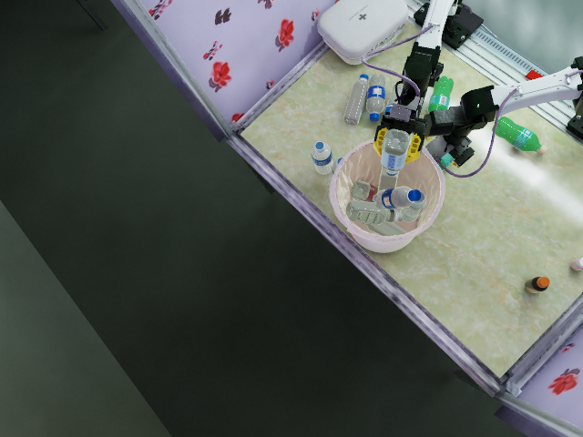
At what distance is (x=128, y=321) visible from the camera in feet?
7.252

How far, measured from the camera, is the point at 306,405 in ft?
6.473

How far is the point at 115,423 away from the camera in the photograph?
5.791ft

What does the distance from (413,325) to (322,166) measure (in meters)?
1.020

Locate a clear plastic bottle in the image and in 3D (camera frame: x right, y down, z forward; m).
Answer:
(351,116), at (0.193, -0.329, 1.413)

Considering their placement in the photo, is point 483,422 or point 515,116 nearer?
point 515,116

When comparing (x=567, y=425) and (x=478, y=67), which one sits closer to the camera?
(x=567, y=425)

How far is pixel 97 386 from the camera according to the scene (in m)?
1.864

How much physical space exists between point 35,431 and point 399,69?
1.687 m

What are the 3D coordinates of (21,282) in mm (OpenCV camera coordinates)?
(-1251, 298, 2021)

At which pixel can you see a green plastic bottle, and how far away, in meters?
[514,137], 1.311 meters

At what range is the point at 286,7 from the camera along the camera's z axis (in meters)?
1.352

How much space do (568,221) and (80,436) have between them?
175.8 cm

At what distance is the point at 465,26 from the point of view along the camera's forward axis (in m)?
1.467

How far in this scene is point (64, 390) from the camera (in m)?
1.673

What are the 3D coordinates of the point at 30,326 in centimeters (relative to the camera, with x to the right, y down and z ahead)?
(-108.7, 44.9, 181.6)

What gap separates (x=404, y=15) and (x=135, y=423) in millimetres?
1925

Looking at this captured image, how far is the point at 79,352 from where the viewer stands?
195.8 cm

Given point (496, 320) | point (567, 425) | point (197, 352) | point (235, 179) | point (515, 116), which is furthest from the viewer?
point (235, 179)
